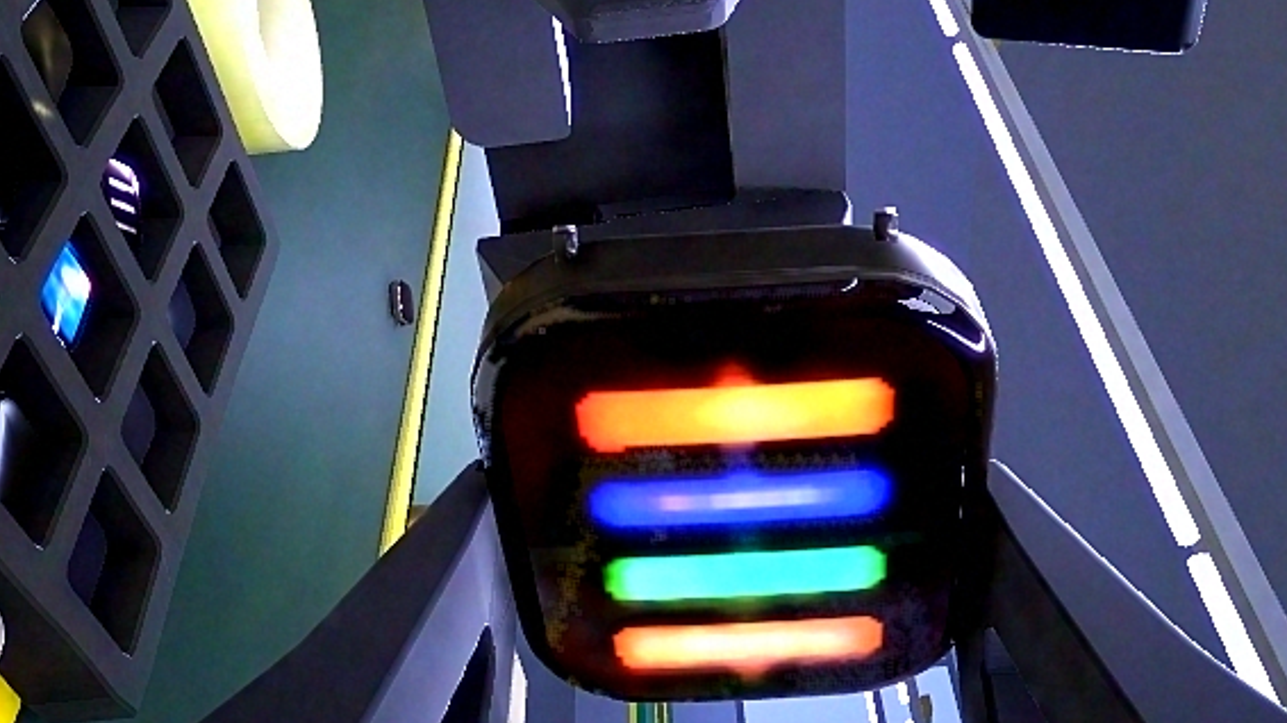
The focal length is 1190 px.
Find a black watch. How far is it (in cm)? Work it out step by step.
Pixel: (794, 469)
Edges: (482, 472), (991, 444)
Apparent span = sqrt((991 - 482)^2 + (472 - 444)^2) = 510 px
Real span ≈ 4.0 cm
Depth = focal length * real span / apparent span = 1190 * 4.0 / 510 = 9.3 cm
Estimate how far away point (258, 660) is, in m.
0.752
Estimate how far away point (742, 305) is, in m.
0.085
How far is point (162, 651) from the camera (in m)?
0.628
